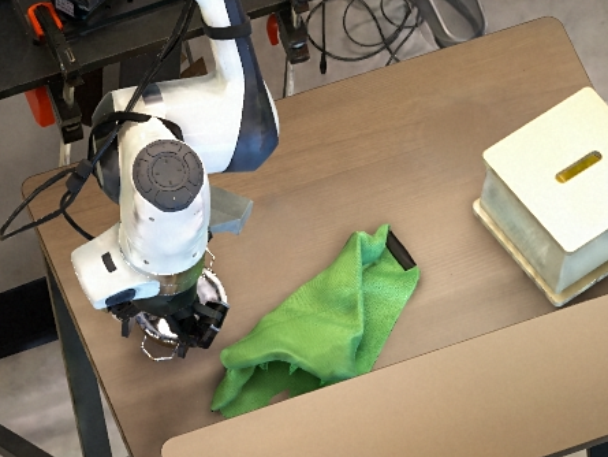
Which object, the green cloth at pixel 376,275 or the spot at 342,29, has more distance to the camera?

The spot at 342,29

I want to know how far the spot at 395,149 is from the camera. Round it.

4.5 m

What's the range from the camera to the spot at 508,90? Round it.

4.6 m

